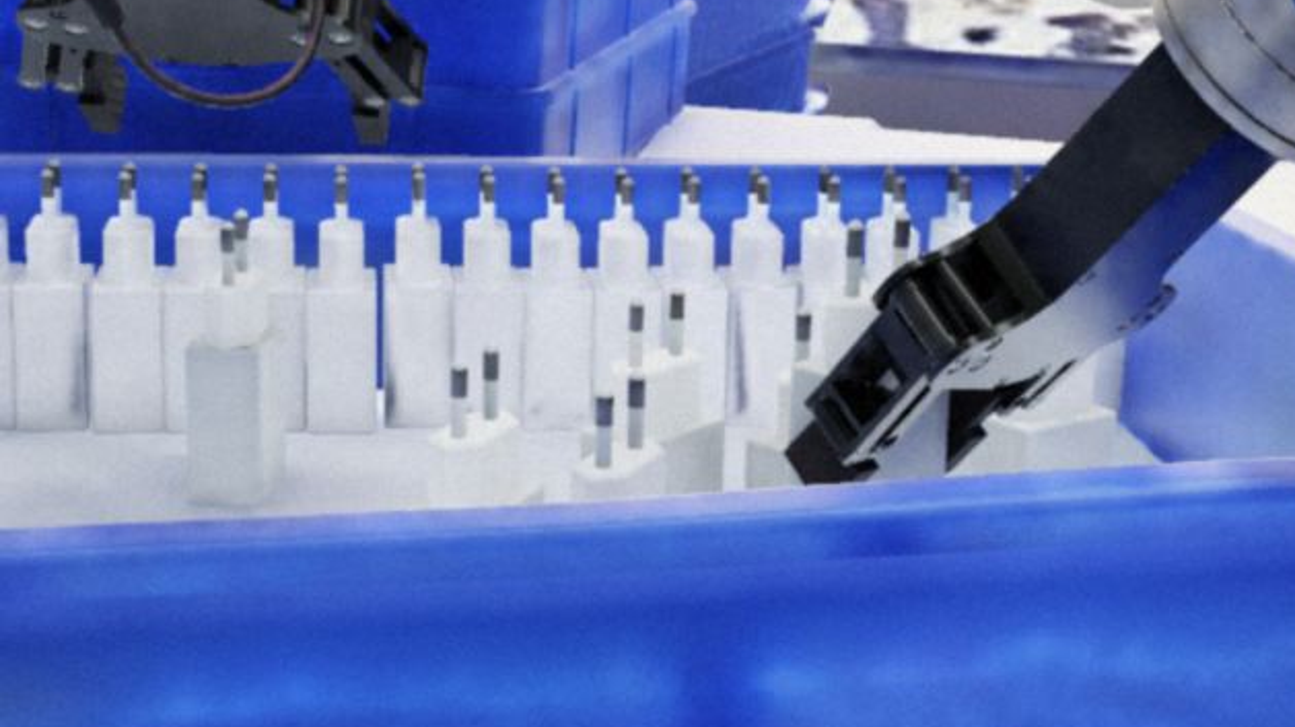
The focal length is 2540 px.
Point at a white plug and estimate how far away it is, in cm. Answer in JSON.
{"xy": [406, 392], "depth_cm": 84.8}
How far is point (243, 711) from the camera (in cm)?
51.0
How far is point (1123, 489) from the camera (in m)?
0.515
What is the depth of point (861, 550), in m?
0.507
